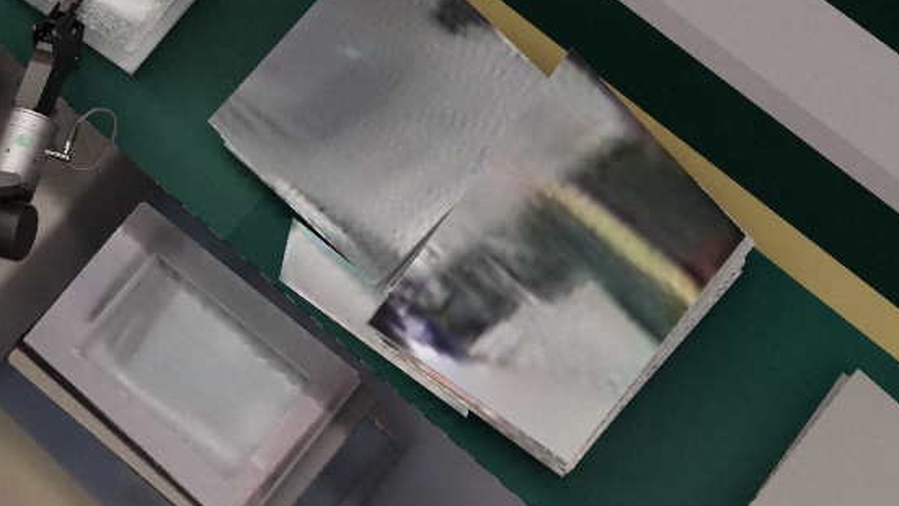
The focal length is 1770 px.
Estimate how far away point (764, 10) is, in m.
0.75
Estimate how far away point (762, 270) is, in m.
1.80
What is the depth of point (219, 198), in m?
1.86
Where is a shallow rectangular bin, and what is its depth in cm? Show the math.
Position in the image: (177, 361)
Endpoints: (76, 276), (295, 463)
Span in pixels = √((295 - 76)² + (463 - 276)²) = 288 px
True span ≈ 36.4 cm
Distance = focal length × true span / span in pixels = 1770 × 36.4 / 288 = 223.7 cm
